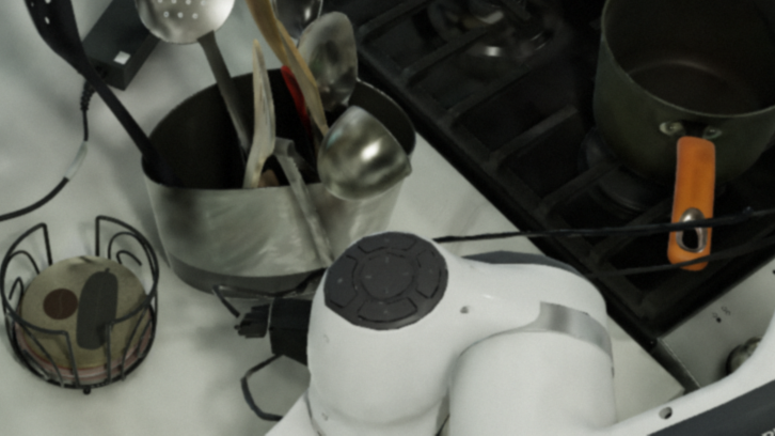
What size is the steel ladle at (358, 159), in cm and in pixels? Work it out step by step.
Actual size ≈ 6.0 cm
Edges: (326, 189), (389, 132)
Apparent size = √((389 - 326)² + (189 - 132)²) = 85 px
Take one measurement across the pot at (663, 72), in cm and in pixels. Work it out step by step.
Actual size ≈ 16.3 cm
Edges: (601, 28), (772, 135)
Apparent size = √((772 - 601)² + (135 - 28)²) = 202 px
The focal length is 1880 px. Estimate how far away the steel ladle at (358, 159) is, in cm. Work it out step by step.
Depth = focal length × actual size / apparent size = 1880 × 6.0 / 85 = 132.7 cm
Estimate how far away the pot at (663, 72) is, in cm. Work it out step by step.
Depth = focal length × actual size / apparent size = 1880 × 16.3 / 202 = 151.7 cm
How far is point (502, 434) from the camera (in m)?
1.044
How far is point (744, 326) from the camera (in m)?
1.503
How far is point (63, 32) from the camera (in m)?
1.372
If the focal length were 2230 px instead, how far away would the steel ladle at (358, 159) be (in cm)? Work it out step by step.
Depth = focal length × actual size / apparent size = 2230 × 6.0 / 85 = 157.4 cm
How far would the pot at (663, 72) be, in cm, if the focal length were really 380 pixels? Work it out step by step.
Depth = focal length × actual size / apparent size = 380 × 16.3 / 202 = 30.7 cm
